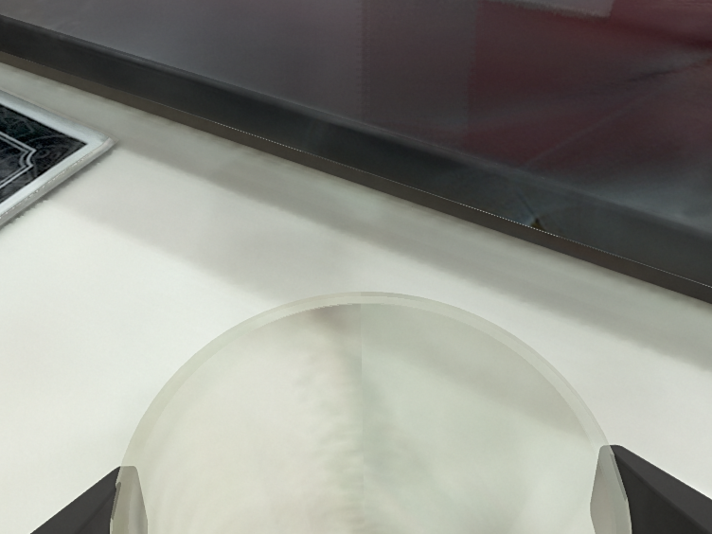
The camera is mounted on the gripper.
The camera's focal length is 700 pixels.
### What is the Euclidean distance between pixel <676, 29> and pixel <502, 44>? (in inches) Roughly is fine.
~3 inches

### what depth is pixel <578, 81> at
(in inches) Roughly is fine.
~10 inches

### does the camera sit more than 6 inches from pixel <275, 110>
yes

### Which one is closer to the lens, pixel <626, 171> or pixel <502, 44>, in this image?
pixel <626, 171>

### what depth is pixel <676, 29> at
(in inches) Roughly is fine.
~11 inches

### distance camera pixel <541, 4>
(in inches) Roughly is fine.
~12 inches

